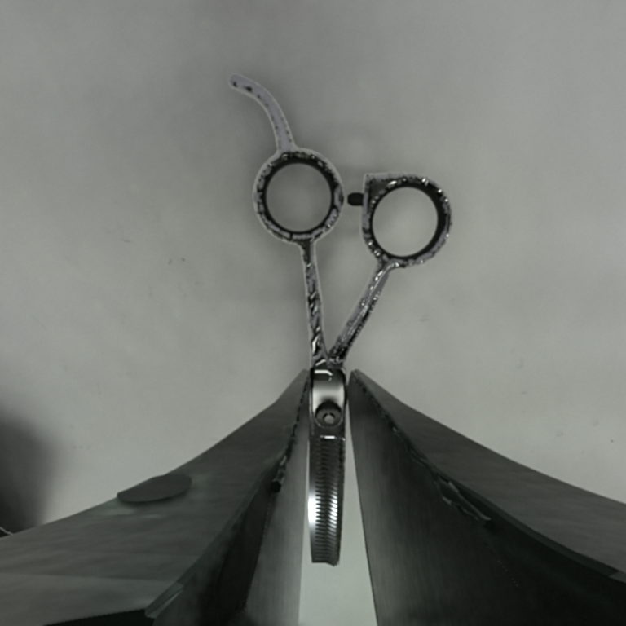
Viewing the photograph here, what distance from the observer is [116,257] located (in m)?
0.135

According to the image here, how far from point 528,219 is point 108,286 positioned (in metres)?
0.185

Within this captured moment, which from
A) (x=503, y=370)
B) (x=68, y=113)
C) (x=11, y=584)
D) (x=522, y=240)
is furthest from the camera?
(x=503, y=370)

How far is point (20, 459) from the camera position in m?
0.167

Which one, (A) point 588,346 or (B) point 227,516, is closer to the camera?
(B) point 227,516

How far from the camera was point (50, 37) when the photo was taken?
11.0 cm

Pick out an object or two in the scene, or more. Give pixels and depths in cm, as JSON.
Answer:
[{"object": "silver thinning scissors", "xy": [324, 435], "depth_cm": 11.0}]

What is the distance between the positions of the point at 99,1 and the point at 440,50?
11.9 centimetres

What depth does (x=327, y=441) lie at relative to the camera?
0.370 feet

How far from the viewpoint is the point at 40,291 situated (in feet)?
0.453

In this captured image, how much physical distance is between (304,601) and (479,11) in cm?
32.4

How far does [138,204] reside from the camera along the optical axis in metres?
0.128

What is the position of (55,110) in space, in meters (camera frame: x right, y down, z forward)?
(-0.095, -0.075, 0.117)

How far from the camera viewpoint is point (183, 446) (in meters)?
0.168

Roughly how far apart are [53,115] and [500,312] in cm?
20.1

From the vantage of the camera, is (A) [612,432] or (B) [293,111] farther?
(A) [612,432]

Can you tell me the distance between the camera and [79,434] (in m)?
0.163

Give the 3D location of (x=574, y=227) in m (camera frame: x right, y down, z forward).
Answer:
(0.114, -0.037, 0.138)
